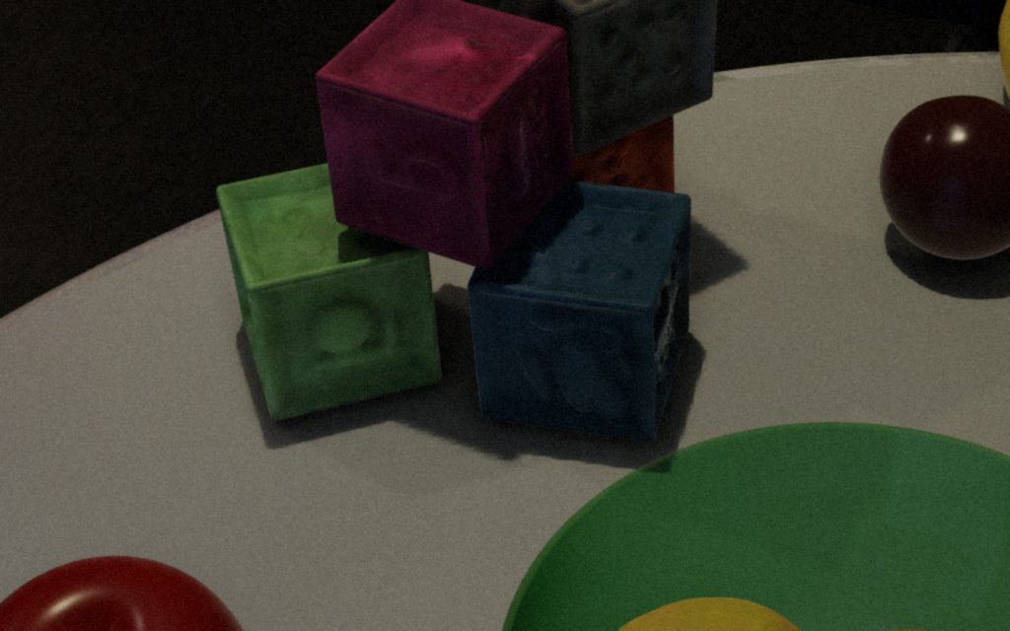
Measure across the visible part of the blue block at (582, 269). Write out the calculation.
True size ≈ 7.5 cm
Opposite edges: (562, 429), (593, 183)
Size in the image = √((593 − 562)² + (429 − 183)²) = 248 px
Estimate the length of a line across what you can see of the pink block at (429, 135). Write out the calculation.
True size ≈ 7.4 cm
Opposite edges: (324, 140), (569, 129)
Size in the image = √((569 − 324)² + (140 − 129)²) = 245 px
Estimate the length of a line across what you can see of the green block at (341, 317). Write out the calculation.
True size ≈ 7.5 cm
Opposite edges: (310, 166), (359, 401)
Size in the image = √((359 − 310)² + (401 − 166)²) = 240 px
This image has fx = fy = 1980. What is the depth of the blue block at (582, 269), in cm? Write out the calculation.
Distance from the camera = focal length × true size ÷ size in the image = 1980 × 7.5 ÷ 248 = 59.9 cm
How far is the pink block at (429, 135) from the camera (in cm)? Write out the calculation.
Distance from the camera = focal length × true size ÷ size in the image = 1980 × 7.4 ÷ 245 = 59.8 cm
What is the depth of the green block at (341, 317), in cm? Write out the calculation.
Distance from the camera = focal length × true size ÷ size in the image = 1980 × 7.5 ÷ 240 = 61.9 cm
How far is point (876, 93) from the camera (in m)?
0.725
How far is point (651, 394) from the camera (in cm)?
58.0
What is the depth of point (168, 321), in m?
0.651
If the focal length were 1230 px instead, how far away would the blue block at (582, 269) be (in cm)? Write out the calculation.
Distance from the camera = focal length × true size ÷ size in the image = 1230 × 7.5 ÷ 248 = 37.2 cm
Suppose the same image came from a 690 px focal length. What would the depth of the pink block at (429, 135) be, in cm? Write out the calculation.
Distance from the camera = focal length × true size ÷ size in the image = 690 × 7.4 ÷ 245 = 20.8 cm
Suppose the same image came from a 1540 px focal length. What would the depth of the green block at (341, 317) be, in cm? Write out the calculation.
Distance from the camera = focal length × true size ÷ size in the image = 1540 × 7.5 ÷ 240 = 48.1 cm
